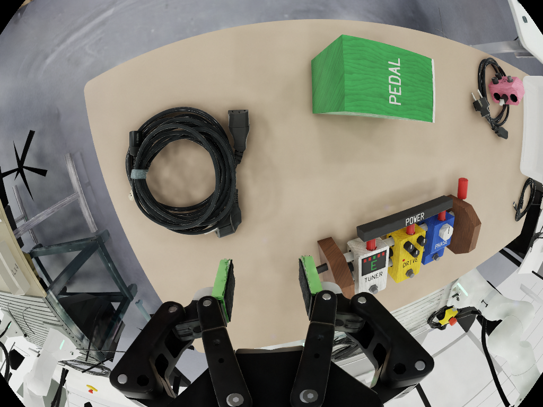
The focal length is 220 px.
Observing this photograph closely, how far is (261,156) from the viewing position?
0.282 metres

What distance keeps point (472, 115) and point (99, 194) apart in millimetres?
1738

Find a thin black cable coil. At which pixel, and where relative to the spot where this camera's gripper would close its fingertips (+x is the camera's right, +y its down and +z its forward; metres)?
(520,202), offset (0.816, -0.049, 0.229)

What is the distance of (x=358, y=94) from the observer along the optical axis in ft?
0.548

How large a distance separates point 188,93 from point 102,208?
1.383m

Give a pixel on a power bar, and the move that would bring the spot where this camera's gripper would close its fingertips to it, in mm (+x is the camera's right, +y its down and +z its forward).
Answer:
(362,230), offset (131, -10, 133)

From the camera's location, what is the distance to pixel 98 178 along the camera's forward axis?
1089 millimetres

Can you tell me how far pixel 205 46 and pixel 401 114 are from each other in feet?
0.792

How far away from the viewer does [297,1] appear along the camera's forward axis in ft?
2.736

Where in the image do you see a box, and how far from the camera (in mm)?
(401,90), 167 mm

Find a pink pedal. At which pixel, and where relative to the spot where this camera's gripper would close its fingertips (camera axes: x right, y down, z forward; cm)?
(496, 98), offset (49.6, -27.7, 10.3)

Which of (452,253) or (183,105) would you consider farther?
(452,253)

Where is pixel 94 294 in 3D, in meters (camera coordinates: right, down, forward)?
(-1.424, 0.735, 1.256)

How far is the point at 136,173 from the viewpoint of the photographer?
0.739 feet

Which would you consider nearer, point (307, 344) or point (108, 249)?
point (307, 344)

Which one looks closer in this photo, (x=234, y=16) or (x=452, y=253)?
(x=452, y=253)

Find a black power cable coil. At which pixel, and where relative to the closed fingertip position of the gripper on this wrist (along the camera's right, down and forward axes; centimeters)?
[499,130], offset (51.5, -21.1, 12.9)

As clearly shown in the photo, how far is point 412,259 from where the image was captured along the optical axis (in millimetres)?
313

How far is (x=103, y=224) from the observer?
1.204 m

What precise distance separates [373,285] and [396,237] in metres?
0.088

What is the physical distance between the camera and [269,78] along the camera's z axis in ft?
0.805

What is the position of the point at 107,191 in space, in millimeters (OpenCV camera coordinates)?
(-1040, -79, 1126)
